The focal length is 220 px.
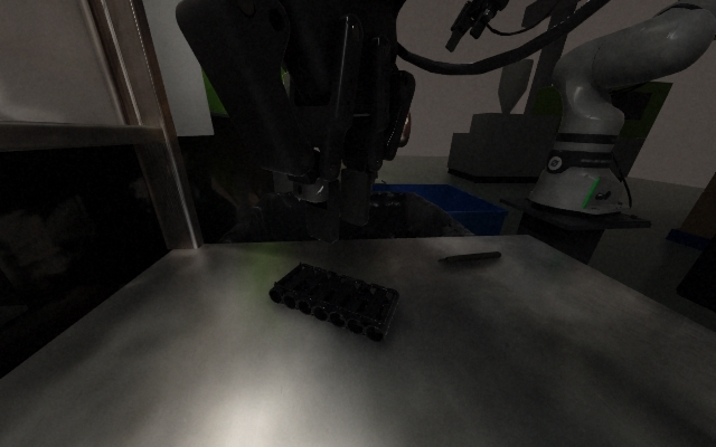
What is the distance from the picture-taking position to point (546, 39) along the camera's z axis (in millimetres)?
92

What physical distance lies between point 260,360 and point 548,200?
2.405 ft

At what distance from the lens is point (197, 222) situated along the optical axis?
1.292 ft

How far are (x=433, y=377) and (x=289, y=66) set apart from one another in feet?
0.82

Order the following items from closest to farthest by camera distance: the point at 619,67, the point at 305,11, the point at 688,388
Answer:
the point at 305,11, the point at 688,388, the point at 619,67

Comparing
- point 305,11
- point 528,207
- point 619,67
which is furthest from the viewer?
point 528,207

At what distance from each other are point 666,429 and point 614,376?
0.131 feet

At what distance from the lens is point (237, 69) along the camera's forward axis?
68 millimetres

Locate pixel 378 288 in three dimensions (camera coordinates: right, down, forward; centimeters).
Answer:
(2.6, 8.2, 27.6)

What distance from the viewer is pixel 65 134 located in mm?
200

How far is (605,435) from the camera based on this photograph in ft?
0.54

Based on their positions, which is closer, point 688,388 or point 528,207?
point 688,388

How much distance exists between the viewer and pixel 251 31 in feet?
0.21

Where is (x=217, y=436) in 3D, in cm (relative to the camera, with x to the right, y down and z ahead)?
(-9.9, 15.0, 15.6)

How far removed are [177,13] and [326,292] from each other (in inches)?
9.82

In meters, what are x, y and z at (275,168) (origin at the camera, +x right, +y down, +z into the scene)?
(-0.036, -0.024, 0.096)

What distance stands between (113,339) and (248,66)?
313 mm

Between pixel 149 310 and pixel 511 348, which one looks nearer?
pixel 511 348

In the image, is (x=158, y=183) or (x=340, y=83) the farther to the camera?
(x=158, y=183)

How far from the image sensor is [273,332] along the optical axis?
9.34 inches

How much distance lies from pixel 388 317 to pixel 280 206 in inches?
27.64

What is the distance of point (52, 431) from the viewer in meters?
0.16

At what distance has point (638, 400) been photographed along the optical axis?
0.19 metres
